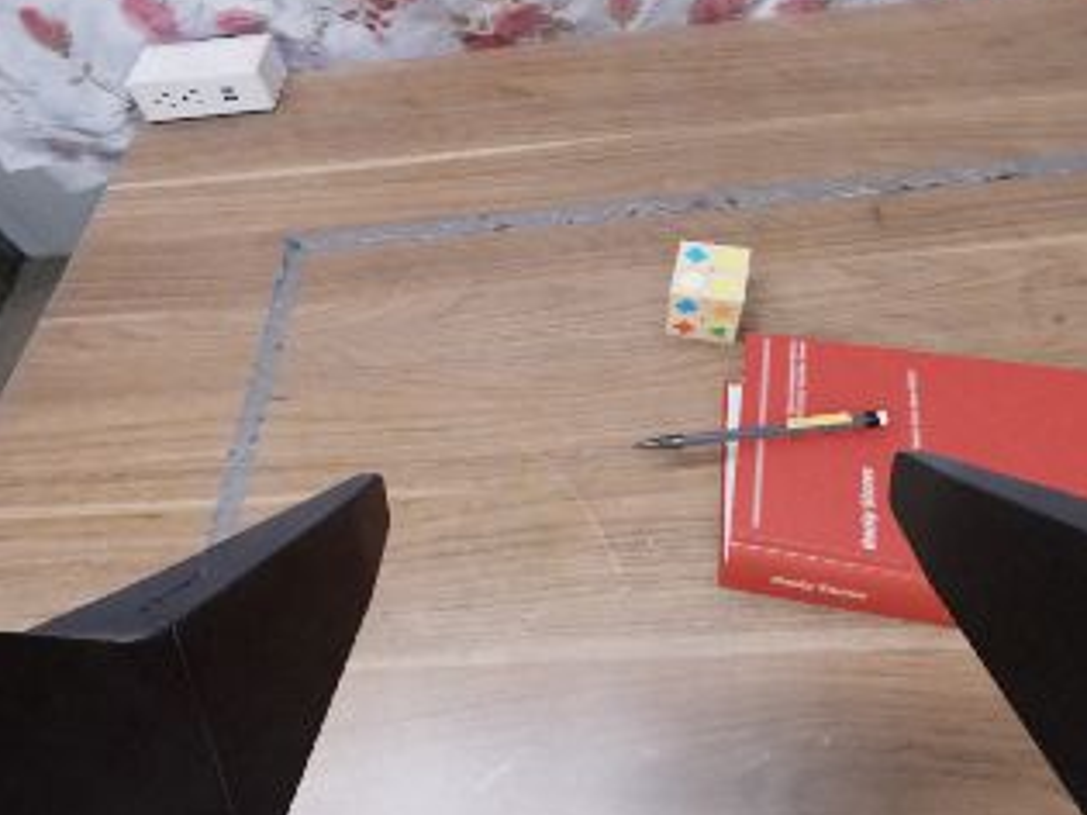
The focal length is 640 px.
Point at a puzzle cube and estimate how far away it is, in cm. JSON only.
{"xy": [722, 267], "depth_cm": 44.4}
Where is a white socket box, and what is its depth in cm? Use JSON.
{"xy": [163, 94], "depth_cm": 65.8}
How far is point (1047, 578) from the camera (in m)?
0.08
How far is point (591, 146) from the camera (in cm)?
59.9
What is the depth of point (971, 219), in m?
0.51
